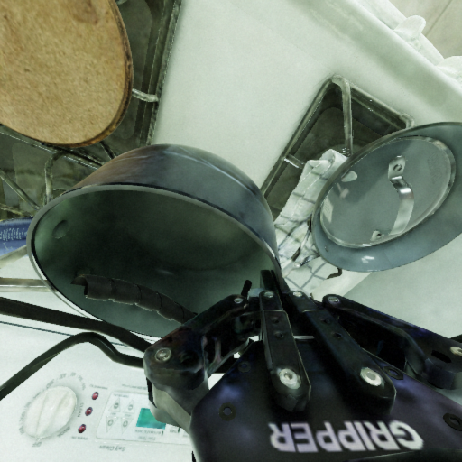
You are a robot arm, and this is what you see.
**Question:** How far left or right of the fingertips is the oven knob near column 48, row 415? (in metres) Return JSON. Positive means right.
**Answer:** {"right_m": -0.258}

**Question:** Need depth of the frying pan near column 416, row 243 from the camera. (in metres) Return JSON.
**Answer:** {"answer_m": 0.306}

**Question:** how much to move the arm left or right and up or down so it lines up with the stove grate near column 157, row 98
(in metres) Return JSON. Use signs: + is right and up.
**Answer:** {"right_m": -0.118, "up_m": 0.177}

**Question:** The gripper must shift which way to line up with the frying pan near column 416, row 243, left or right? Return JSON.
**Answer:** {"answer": "right"}

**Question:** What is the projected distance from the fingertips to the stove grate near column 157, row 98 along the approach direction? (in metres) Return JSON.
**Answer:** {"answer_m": 0.122}

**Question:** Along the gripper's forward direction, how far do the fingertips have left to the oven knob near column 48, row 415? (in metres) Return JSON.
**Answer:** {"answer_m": 0.051}

